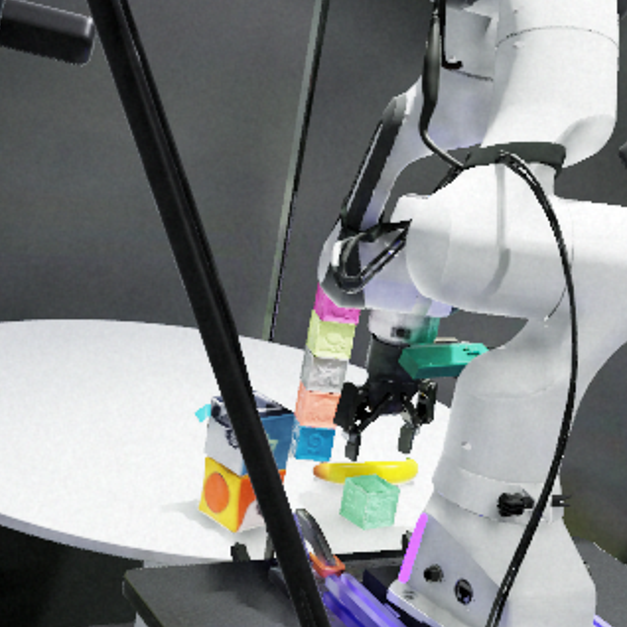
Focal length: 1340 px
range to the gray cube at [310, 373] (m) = 1.91
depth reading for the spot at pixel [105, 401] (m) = 2.05
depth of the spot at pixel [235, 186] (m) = 2.65
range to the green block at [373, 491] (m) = 1.74
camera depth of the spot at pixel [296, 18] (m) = 2.61
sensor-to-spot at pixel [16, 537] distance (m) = 2.64
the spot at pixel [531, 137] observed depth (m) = 1.17
